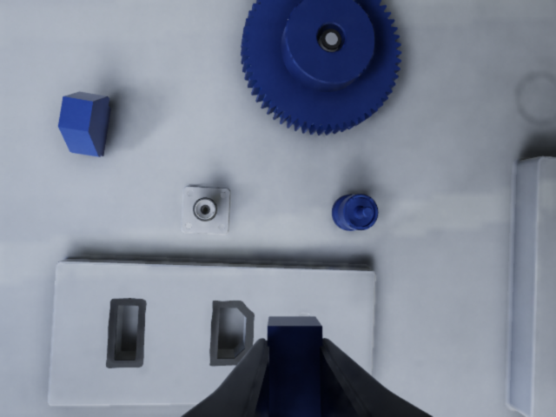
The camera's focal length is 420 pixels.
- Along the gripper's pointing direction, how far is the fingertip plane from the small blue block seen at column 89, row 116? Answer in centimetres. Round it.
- 6 centimeters.
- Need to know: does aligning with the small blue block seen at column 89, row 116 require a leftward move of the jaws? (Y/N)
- Y.
